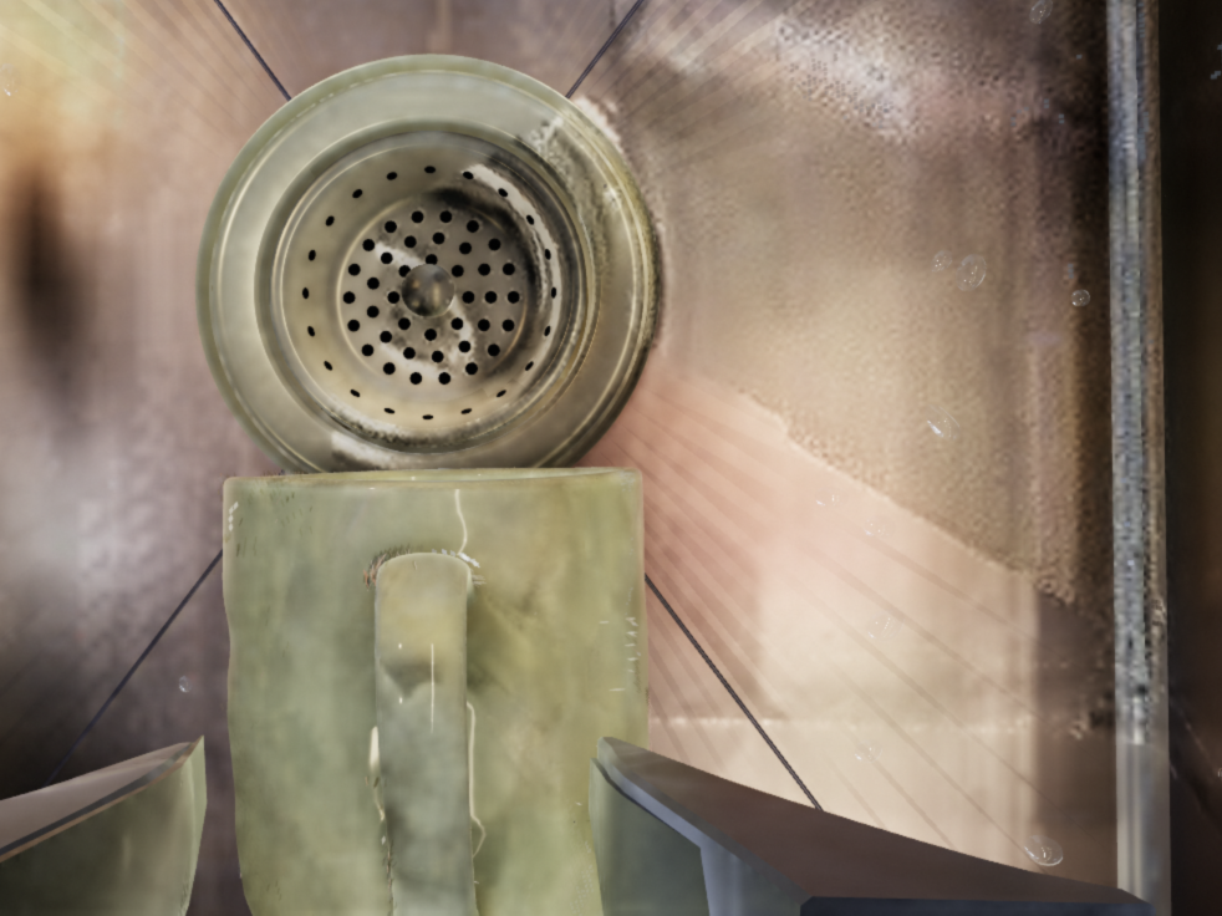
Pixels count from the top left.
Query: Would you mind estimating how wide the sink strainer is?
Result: 3.2 inches
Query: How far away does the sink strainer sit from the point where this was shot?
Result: 13.4 inches
